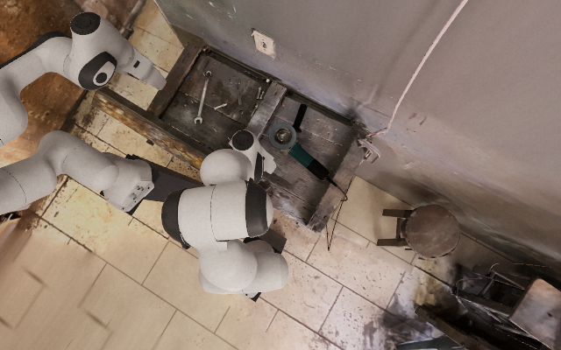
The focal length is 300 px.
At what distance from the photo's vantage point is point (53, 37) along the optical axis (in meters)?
0.74

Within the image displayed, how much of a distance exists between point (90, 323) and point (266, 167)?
1.88 m

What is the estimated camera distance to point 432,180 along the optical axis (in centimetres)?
141.4

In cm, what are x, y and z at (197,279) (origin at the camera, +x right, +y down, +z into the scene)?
(-56.5, 71.4, 202.1)

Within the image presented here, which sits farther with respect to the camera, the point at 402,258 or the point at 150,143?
the point at 402,258

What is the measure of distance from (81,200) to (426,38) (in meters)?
2.36

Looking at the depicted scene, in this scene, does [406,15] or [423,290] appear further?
[423,290]

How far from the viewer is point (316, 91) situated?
3.938ft

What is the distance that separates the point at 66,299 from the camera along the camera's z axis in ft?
6.71

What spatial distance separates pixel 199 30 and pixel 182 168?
3.638ft

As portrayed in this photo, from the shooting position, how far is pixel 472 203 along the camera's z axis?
55.28 inches

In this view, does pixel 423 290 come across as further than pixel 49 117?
No

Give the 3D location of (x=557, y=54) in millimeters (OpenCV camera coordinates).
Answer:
(503, -219, 539)

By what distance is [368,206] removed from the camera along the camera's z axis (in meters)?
2.04

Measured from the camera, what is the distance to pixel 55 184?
823mm

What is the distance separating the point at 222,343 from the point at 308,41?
1.90 m

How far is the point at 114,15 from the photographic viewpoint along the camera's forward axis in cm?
223.4
